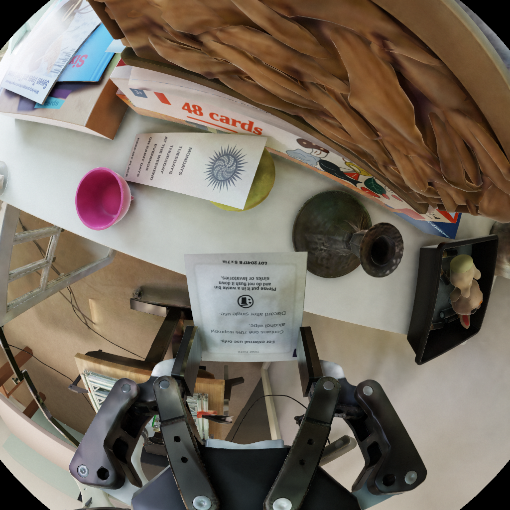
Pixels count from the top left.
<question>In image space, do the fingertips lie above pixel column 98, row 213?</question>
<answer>No.</answer>
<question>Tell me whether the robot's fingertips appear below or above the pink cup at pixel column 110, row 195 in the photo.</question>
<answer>Below.</answer>
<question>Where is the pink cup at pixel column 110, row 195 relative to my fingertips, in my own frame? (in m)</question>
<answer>Left 0.148 m, then up 0.071 m, then forward 0.105 m.</answer>
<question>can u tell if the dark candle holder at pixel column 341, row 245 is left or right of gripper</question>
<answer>Right.</answer>
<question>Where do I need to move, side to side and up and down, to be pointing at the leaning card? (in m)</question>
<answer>Left 0.031 m, then up 0.097 m.</answer>
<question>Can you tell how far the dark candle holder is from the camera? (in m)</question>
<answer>0.193 m.</answer>
